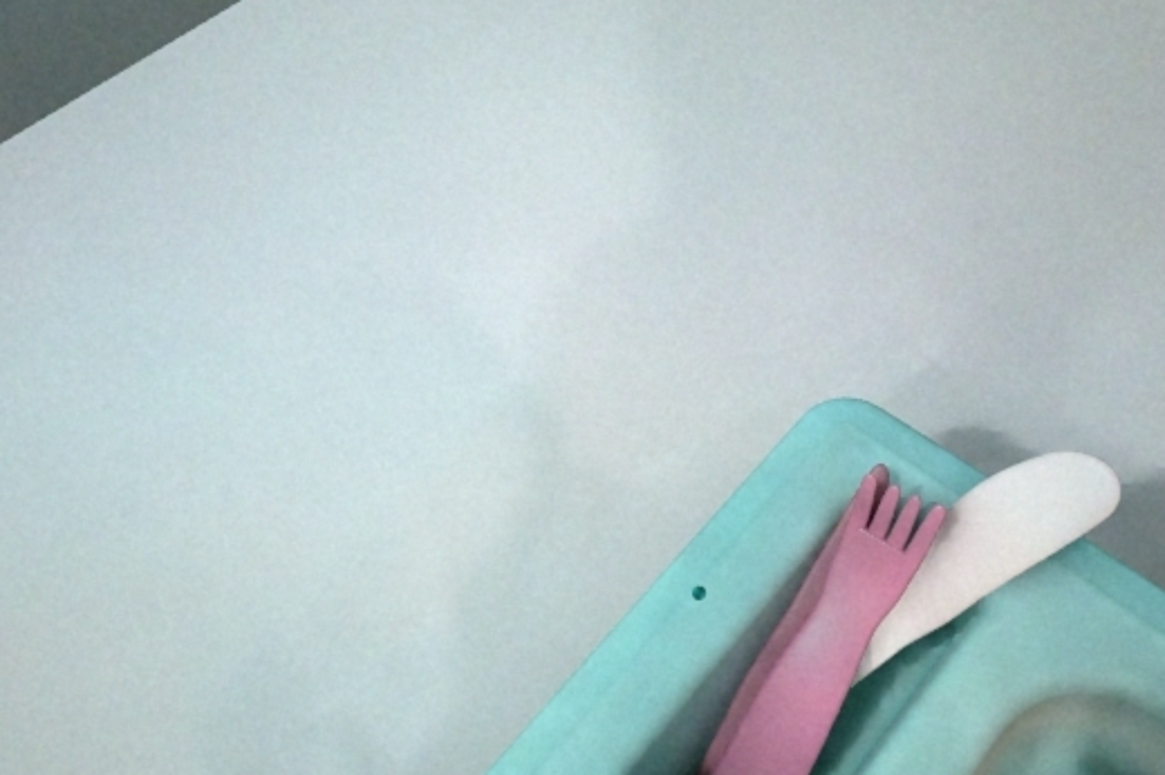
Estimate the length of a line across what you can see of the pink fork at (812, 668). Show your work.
Actual size: about 1.8 cm
Edges: (782, 653), (849, 687)
Size in pixels = sqrt((849 - 782)^2 + (687 - 653)^2) = 75 px
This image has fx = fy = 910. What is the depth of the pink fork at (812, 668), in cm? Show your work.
Distance = focal length * actual size / size in pixels = 910 * 1.8 / 75 = 21.8 cm
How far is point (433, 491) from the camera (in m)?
0.37
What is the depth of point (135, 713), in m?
0.35
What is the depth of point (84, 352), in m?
0.44
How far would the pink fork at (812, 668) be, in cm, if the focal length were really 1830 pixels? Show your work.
Distance = focal length * actual size / size in pixels = 1830 * 1.8 / 75 = 43.9 cm
